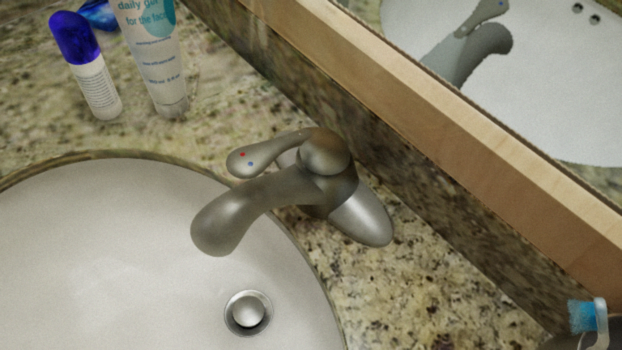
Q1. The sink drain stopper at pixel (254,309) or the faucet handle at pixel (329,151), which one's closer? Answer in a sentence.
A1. The faucet handle is in front.

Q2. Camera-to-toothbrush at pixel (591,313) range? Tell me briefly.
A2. About 23.5 cm from the camera.

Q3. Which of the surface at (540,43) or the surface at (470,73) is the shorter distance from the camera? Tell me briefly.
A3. Looks like the surface at (540,43).

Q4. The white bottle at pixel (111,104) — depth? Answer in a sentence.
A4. That's 50.7 cm.

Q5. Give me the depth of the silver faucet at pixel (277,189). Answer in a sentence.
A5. It's 39.4 cm away.

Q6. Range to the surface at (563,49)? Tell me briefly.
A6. Approximately 28.0 cm.

